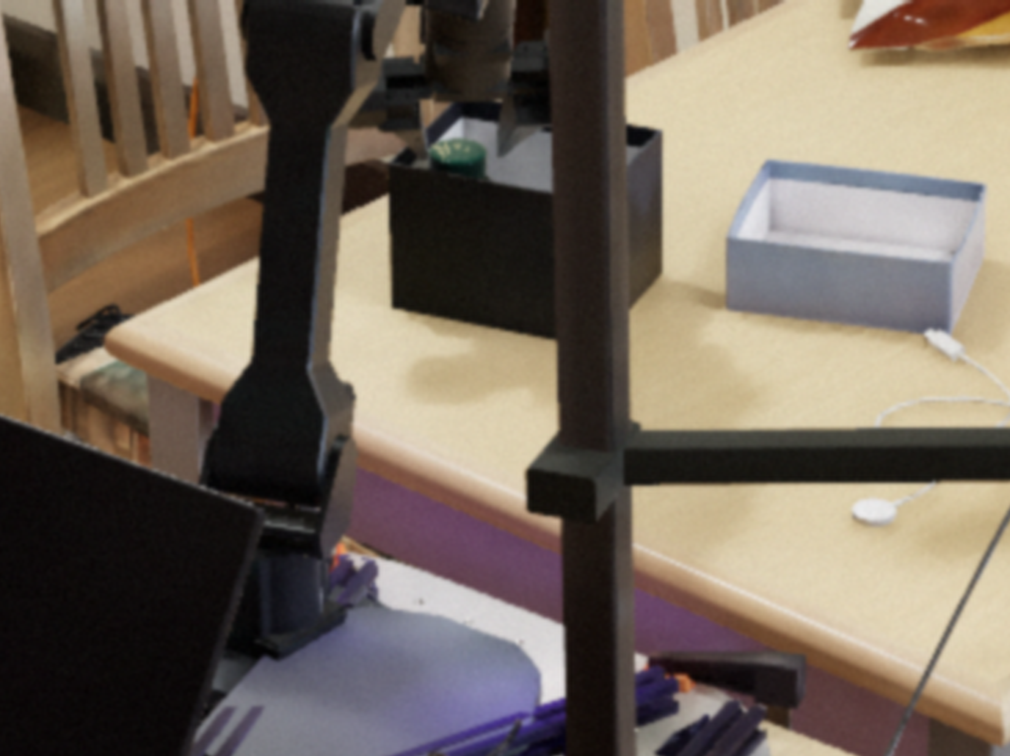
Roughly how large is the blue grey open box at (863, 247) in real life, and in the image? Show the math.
Actual size ≈ 17.7 cm
Endpoints: (729, 231), (981, 262)
Apparent size = √((981 − 729)² + (262 − 231)²) = 254 px
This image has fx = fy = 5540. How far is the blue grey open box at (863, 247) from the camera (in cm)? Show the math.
Depth = focal length × actual size / apparent size = 5540 × 17.7 / 254 = 386.1 cm
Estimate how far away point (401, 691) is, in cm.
332.5
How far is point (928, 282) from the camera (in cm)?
369.9
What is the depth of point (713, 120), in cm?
400.7
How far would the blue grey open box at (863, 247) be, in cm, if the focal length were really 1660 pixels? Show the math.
Depth = focal length × actual size / apparent size = 1660 × 17.7 / 254 = 115.7 cm
